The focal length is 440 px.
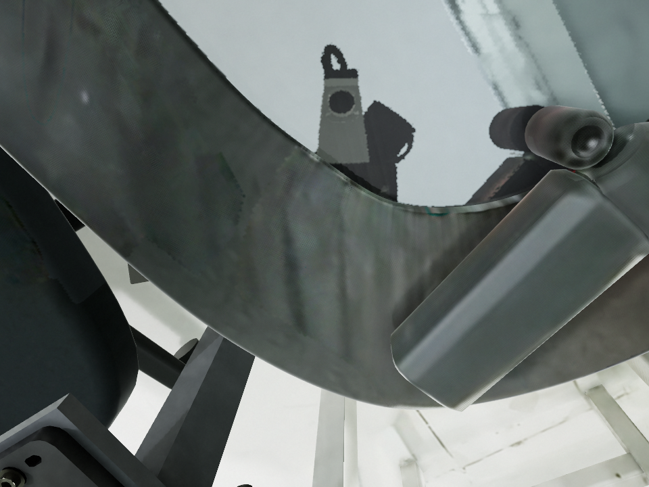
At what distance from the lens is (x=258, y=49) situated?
0.180 m

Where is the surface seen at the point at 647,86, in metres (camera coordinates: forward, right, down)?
(0.178, 0.129, -0.063)

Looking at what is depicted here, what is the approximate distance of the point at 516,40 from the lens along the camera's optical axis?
0.572 feet

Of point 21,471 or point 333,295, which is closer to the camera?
point 333,295

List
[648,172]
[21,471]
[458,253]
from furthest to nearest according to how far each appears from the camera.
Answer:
[21,471], [458,253], [648,172]

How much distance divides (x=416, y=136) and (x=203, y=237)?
0.105 meters

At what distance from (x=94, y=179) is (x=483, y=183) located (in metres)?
0.172

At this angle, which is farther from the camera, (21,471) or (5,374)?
(5,374)

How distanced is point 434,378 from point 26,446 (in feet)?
0.682

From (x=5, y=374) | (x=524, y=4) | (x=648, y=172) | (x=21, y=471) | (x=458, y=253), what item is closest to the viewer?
(x=648, y=172)

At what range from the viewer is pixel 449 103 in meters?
0.184

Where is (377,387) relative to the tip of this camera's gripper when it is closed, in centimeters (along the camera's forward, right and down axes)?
(13.8, 2.2, 2.0)

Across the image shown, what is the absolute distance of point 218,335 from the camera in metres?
0.450

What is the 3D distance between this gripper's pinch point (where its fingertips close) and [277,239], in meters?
0.127

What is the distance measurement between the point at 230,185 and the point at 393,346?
0.330 ft

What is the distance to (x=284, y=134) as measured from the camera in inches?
7.37

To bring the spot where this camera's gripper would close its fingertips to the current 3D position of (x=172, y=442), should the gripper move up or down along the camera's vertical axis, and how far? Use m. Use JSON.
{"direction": "down", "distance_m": 0.086}

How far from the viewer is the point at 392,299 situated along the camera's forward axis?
0.689ft

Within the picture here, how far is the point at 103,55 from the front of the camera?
0.582ft

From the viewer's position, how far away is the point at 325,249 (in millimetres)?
202

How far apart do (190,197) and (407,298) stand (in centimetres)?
11.0

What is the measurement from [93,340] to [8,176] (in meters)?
0.143

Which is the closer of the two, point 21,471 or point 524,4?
point 524,4

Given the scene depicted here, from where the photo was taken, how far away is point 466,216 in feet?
0.635

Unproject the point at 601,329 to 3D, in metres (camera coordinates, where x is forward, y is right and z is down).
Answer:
(0.210, 0.130, 0.041)

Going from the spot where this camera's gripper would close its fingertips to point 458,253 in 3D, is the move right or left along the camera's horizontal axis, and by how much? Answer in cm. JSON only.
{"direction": "right", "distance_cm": 5.5}

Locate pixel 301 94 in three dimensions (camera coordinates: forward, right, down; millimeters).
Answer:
(186, -9, -62)
